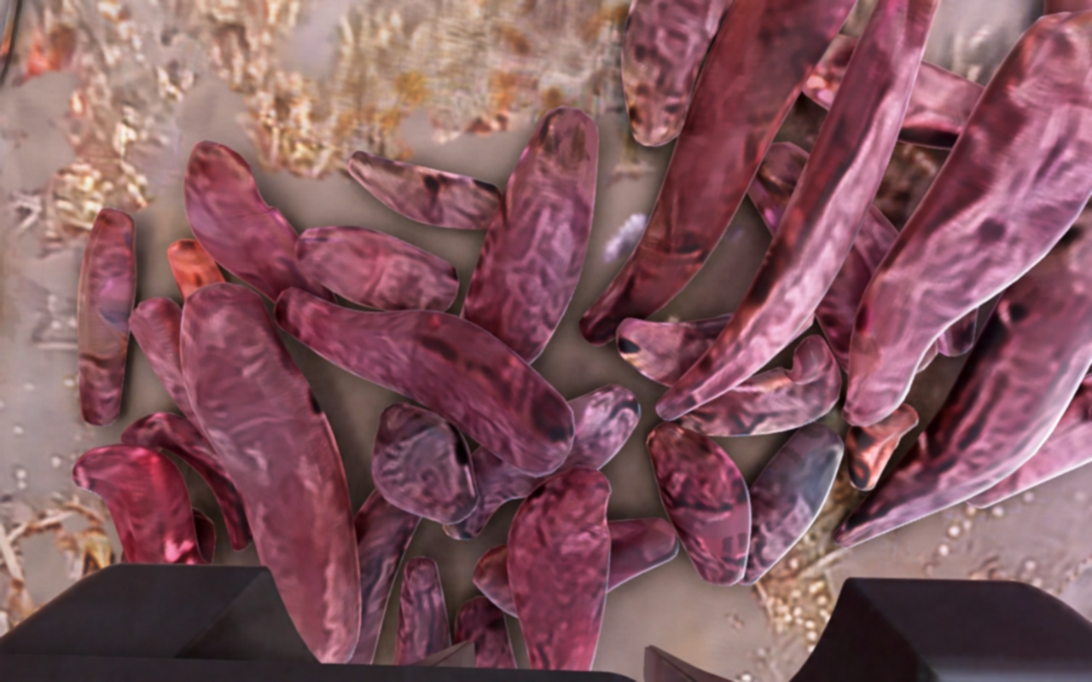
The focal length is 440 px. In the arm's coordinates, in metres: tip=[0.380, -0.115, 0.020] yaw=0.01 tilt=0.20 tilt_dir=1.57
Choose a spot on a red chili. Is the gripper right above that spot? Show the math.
Red chili: pixel (552, 544)
Where the gripper would land: (559, 638)
Gap right in the image ≈ -0.002 m
Gap up in the image ≈ 0.029 m
Image right, in the arm's axes = (cos(yaw), sin(yaw)) = (cos(0.01), sin(0.01)) = (1.000, 0.010)
Image up, in the arm's axes = (-sin(yaw), cos(yaw)) = (-0.010, 1.000)
Move = gap right × image right + gap up × image up = -0.002 × (1.000, 0.010) + 0.029 × (-0.010, 1.000) = (-0.002, 0.029) m
Target = tip + move = (0.380, -0.115) + (-0.002, 0.029) = (0.378, -0.086) m
Distance to move = √((-0.002)² + 0.029²) = 0.029 m
Lined up (within 0.02 m)? 0.029 ≥ 0.02, so no
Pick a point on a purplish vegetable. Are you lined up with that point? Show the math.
Purplish vegetable: pixel (675, 58)
Where the gripper would land: (559, 638)
Gap right in the image ≈ 0.041 m
Gap up in the image ≈ 0.194 m
Image right, in the arm's axes = (cos(yaw), sin(yaw)) = (cos(0.01), sin(0.01)) = (1.000, 0.010)
Image up, in the arm's axes = (-sin(yaw), cos(yaw)) = (-0.010, 1.000)
Move = gap right × image right + gap up × image up = 0.041 × (1.000, 0.010) + 0.194 × (-0.010, 1.000) = (0.039, 0.194) m
Target = tip + move = (0.380, -0.115) + (0.039, 0.194) = (0.419, 0.079) m
Distance to move = √(0.039² + 0.194²) = 0.198 m
Lined up (within 0.02 m)? 0.198 ≥ 0.02, so no
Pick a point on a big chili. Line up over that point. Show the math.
Big chili: pixel (277, 407)
Where the gripper would land: (559, 638)
Gap right in the image ≈ -0.096 m
Gap up in the image ≈ 0.074 m
Image right, in the arm's axes = (cos(yaw), sin(yaw)) = (cos(0.01), sin(0.01)) = (1.000, 0.010)
Image up, in the arm's axes = (-sin(yaw), cos(yaw)) = (-0.010, 1.000)
Move = gap right × image right + gap up × image up = -0.096 × (1.000, 0.010) + 0.074 × (-0.010, 1.000) = (-0.097, 0.073) m
Target = tip + move = (0.380, -0.115) + (-0.097, 0.073) = (0.283, -0.042) m
Distance to move = √((-0.097)² + 0.073²) = 0.121 m
Already lined up (within 0.02 m)? 0.121 ≥ 0.02, so no
